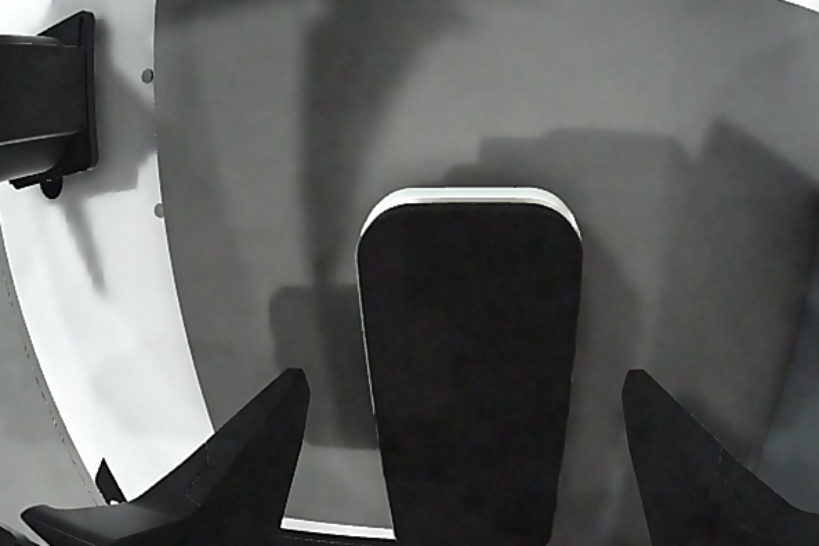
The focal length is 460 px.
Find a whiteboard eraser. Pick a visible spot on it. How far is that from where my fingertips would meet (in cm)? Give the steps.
Where the fingertips would meet: at (463, 385), depth ≈ 12.0 cm
Whiteboard eraser: at (444, 304), depth ≈ 11.5 cm
Forward = object depth - fingertip depth = 11.5 - 12.0 = -0.5 cm
Right of the fingertips ≈ -0.5 cm
Down from the fingertips ≈ -2.1 cm
Straight-line distance = √(forward² + right² + down²) = √((-0.5)² + (-0.5)² + (-2.1)²) = 2.2 cm
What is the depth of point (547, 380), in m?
0.123
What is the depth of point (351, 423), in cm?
16.7
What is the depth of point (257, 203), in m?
0.136
